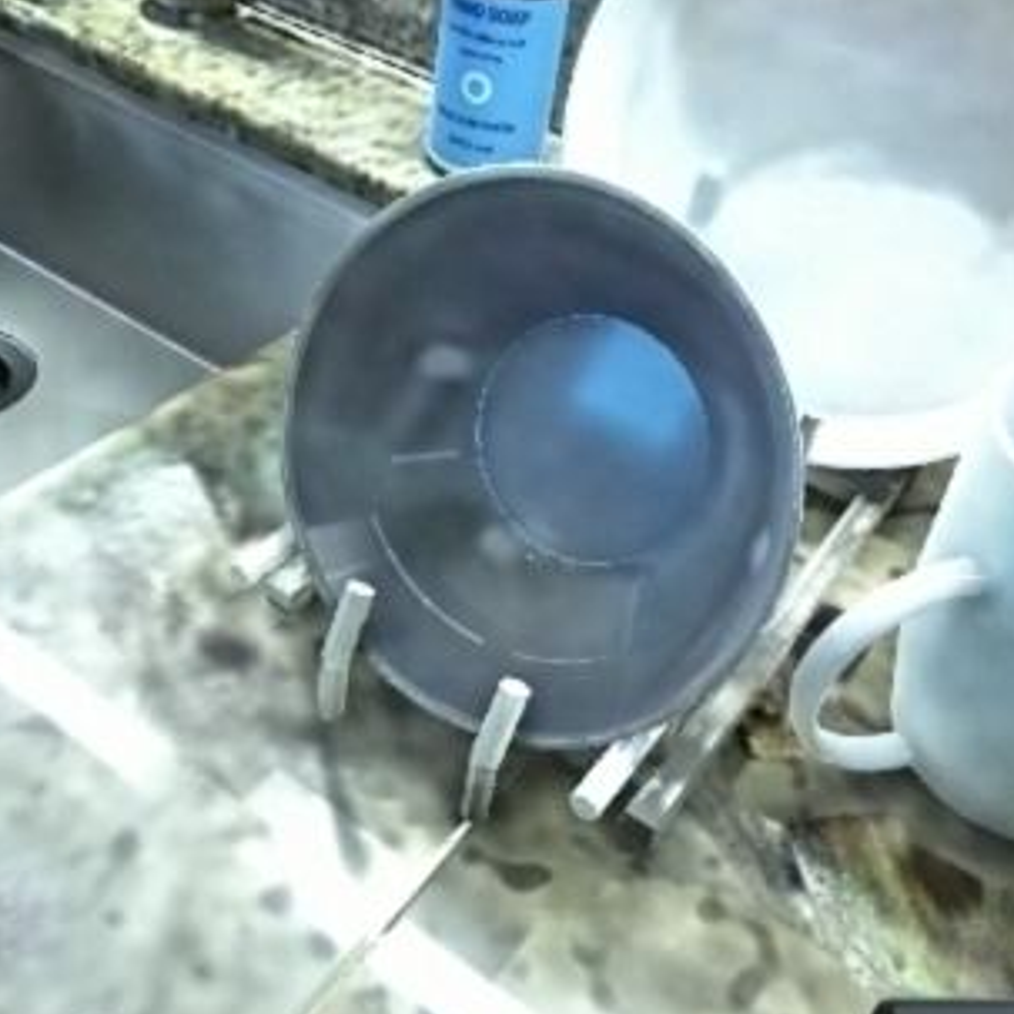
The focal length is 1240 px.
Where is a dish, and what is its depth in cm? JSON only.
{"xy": [547, 507], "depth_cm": 35.4}
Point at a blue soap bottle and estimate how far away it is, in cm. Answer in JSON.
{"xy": [507, 118], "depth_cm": 59.3}
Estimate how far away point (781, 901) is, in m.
0.32
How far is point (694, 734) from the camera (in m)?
0.34
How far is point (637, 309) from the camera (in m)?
0.33
